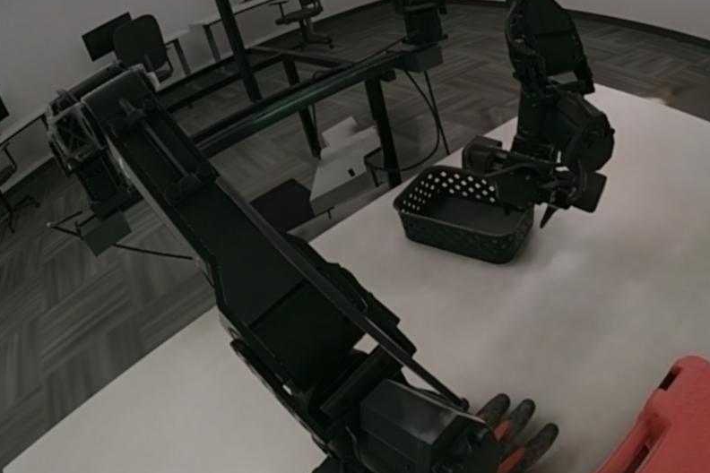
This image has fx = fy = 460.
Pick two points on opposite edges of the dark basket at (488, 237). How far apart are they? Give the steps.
Actual size ≈ 20.6 cm
Edge pixels: (398, 193), (529, 231)
Size in pixels = √((529 − 398)² + (231 − 193)²) = 136 px
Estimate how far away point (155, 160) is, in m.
0.227
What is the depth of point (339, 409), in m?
0.228
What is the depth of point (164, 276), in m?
2.058
